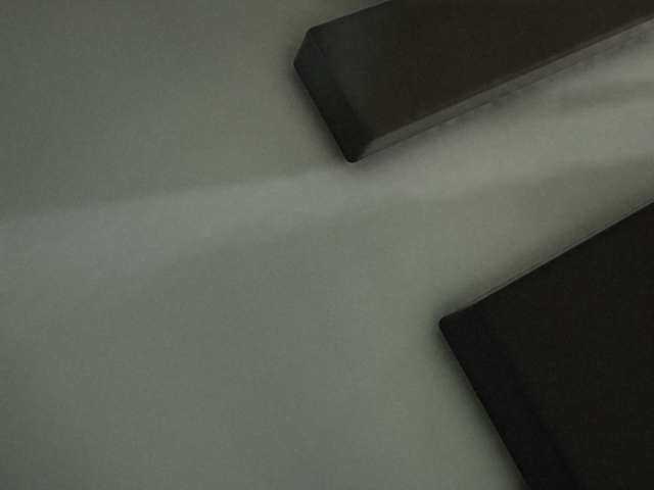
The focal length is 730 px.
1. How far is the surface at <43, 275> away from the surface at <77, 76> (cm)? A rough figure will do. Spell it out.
nine centimetres
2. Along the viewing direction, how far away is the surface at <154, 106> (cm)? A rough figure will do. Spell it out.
thirty-four centimetres
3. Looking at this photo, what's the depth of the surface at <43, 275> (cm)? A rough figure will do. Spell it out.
thirty centimetres
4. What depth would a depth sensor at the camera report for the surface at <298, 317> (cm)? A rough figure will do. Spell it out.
thirty-three centimetres
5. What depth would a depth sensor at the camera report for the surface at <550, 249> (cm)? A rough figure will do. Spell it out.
thirty-seven centimetres
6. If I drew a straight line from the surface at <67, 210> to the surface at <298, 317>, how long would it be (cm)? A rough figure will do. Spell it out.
eleven centimetres
